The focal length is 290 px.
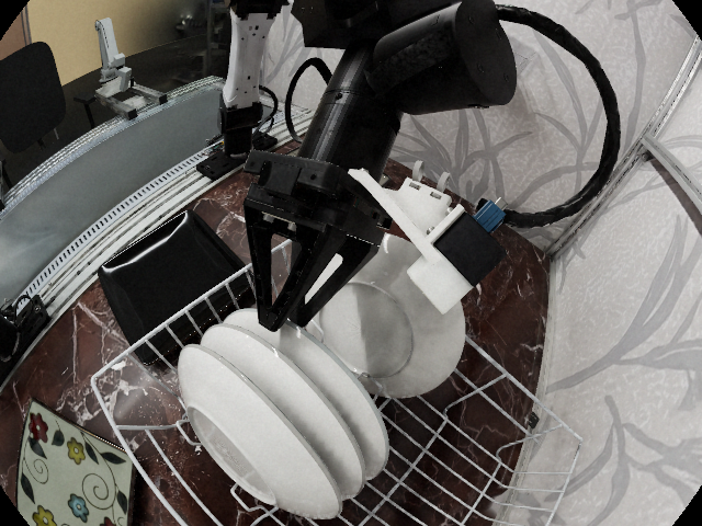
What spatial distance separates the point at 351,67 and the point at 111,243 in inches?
19.56

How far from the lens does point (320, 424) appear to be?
0.530 feet

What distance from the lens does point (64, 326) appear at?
0.908 ft

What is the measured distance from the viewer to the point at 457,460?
11.86 inches

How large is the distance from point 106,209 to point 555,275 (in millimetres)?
1035

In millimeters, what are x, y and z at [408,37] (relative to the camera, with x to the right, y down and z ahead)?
(28, -110, 107)

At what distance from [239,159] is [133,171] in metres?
0.268

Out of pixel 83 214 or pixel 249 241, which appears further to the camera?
pixel 83 214

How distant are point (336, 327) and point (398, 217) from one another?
7.54 inches

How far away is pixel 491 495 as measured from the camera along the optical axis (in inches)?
10.68

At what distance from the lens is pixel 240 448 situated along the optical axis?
15.5cm

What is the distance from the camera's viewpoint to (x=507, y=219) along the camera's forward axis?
0.146 m

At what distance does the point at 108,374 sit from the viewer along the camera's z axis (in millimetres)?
267

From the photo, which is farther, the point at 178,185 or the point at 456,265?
the point at 178,185

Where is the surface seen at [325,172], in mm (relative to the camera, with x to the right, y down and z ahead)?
(-12, -42, 128)

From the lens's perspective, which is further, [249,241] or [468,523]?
[468,523]

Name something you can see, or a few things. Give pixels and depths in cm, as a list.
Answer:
- white wire dish rack (491, 361): 27.8 cm

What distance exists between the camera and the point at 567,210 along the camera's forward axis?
137mm
